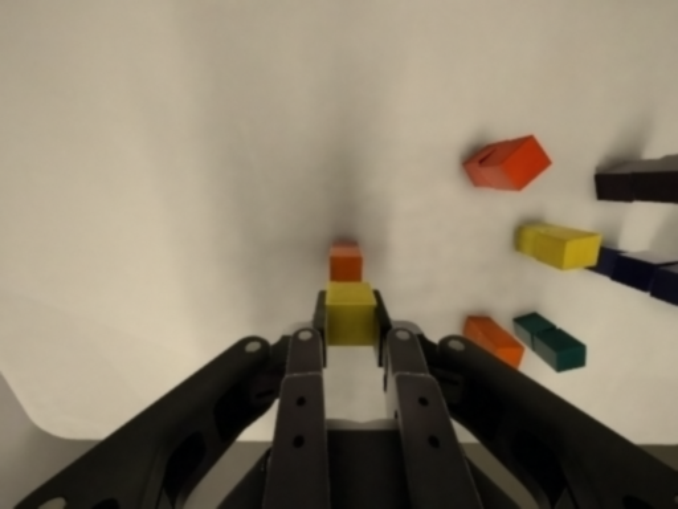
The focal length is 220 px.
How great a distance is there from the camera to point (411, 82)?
175mm

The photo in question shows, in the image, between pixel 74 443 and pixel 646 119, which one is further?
pixel 74 443

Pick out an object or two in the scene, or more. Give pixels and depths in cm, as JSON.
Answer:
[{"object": "yellow block", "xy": [523, 237], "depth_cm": 20.6}, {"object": "black block", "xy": [617, 183], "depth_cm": 18.1}, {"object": "yellow cube", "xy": [356, 301], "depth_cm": 10.9}, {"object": "dark green block", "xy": [531, 326], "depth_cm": 22.7}, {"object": "red cube", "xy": [518, 161], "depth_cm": 14.5}, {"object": "dark teal cube", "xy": [568, 351], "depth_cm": 19.6}]

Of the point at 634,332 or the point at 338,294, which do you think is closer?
the point at 338,294

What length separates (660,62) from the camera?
170 mm

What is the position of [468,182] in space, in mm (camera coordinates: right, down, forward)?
(118, -66, 199)

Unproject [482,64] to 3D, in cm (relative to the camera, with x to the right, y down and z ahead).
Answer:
(11.3, -15.0, 17.1)

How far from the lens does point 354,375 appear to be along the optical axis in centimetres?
27.3

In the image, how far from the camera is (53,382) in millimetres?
279

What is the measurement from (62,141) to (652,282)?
50.7 centimetres

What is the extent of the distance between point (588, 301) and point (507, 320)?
86mm

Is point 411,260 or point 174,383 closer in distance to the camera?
point 411,260

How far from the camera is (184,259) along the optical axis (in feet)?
0.73

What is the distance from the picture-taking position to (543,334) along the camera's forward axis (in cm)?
21.6

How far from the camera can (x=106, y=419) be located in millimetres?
300

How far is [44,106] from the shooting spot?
0.594 feet

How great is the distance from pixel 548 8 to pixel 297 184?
0.753 ft

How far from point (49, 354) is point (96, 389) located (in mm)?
67
